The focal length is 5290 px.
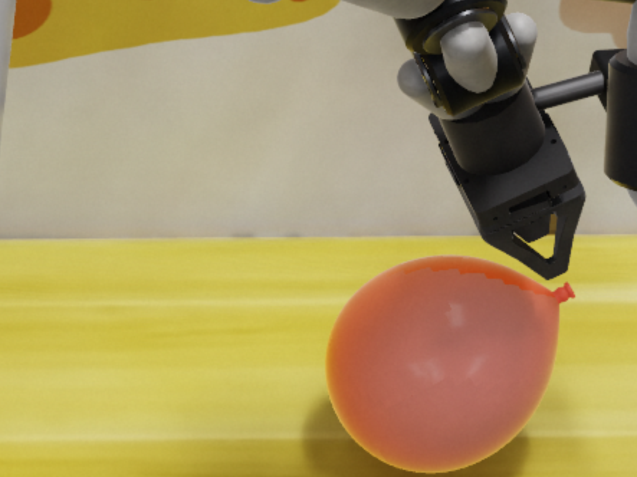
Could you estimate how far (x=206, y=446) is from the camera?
3.293 metres

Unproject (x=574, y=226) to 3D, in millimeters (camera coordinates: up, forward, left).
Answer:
(7, 3190, -154)

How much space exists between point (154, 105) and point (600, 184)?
31.6 cm

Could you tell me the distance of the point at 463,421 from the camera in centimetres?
322.5

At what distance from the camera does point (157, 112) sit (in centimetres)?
338.2

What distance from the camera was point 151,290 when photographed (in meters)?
3.409

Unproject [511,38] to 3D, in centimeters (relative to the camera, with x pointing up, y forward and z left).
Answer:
(11.6, 306.6, -11.2)

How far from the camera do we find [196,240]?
345.7 centimetres

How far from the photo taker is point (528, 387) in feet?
10.636

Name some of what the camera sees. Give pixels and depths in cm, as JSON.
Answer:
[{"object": "inflated red balloon", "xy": [424, 405], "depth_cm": 321.8}]

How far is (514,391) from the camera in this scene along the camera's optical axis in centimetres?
323.3

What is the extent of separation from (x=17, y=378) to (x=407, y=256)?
299 millimetres

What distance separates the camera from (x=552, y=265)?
3215 mm

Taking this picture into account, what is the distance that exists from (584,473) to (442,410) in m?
0.141
